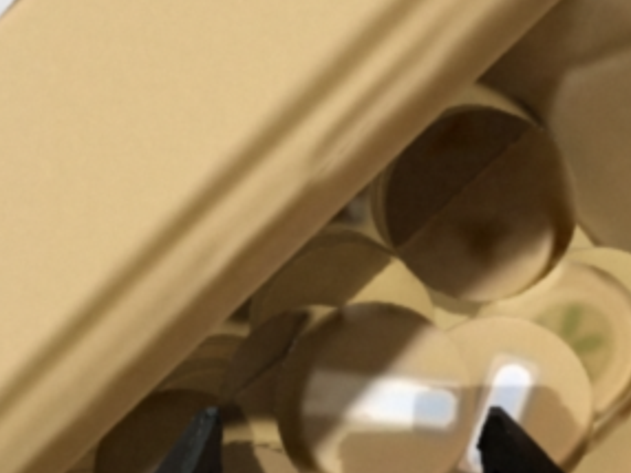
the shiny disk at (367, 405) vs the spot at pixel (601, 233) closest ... the shiny disk at (367, 405)
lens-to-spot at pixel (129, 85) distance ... 82 millimetres
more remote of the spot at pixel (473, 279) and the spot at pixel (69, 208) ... the spot at pixel (473, 279)
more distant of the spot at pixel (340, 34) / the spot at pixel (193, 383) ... the spot at pixel (193, 383)
